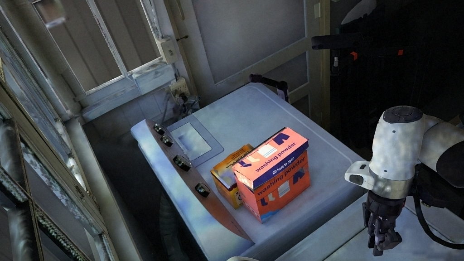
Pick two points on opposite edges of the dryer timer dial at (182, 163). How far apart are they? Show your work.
Physical size ≈ 6.8 cm
Opposite edges: (175, 156), (189, 169)
Size in the image = √((189 − 175)² + (169 − 156)²) = 19 px
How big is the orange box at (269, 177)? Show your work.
Physical size ≈ 26.4 cm
Opposite edges: (241, 198), (307, 150)
Size in the image = √((307 − 241)² + (198 − 150)²) = 82 px
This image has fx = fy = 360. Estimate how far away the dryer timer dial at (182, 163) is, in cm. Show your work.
Distance from the camera = focal length × physical size ÷ size in the image = 360 × 6.8 ÷ 19 = 128.8 cm
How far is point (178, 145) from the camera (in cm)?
151.5
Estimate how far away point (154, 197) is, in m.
2.009
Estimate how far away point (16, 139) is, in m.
0.644
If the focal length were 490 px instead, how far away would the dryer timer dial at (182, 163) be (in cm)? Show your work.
Distance from the camera = focal length × physical size ÷ size in the image = 490 × 6.8 ÷ 19 = 175.4 cm
